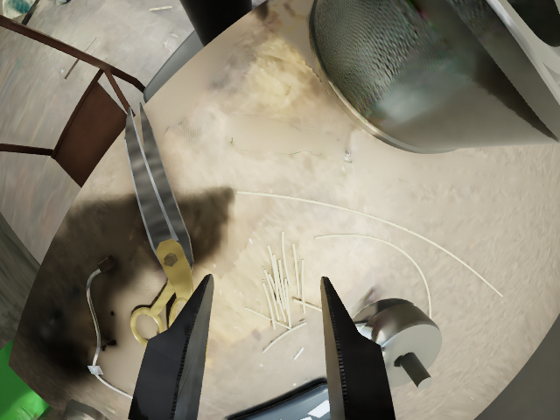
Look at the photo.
What's the z-distance of the yellow handled scissors seen at (155, 218) from the camera? Tell me briefly. I'd say 18.9 cm.
Between the brown chair seen at (92, 110) and the charging cable seen at (102, 268), which is at greater depth? Tell me briefly. That's the brown chair.
Of the point at (103, 133) and the point at (350, 326), which one is farther from the camera? Tell me briefly. The point at (103, 133) lies farther out.
Camera-to-point at (433, 152) range? Tell me briefly. 19.0 cm, roughly.
